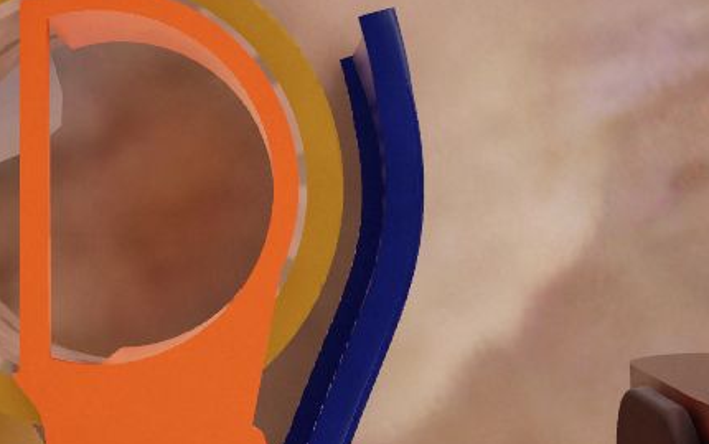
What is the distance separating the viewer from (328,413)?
234 mm

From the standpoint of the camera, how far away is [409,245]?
0.773 ft

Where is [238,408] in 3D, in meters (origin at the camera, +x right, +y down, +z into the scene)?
(-0.022, 0.035, 0.237)

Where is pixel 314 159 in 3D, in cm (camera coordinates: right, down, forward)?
(-0.8, -1.2, 24.1)

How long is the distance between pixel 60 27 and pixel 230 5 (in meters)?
0.036

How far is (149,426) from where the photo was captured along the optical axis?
0.772ft

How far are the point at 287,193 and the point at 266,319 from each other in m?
0.024

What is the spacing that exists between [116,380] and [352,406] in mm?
45

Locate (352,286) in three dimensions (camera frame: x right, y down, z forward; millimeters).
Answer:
(-1, 15, 292)

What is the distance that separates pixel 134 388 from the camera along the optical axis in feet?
0.772

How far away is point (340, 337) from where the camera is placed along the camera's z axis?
292 millimetres

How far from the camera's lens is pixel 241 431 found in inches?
9.32

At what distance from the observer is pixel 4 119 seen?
279mm

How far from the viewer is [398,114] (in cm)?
23.6

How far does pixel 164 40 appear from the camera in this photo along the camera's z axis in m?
0.264
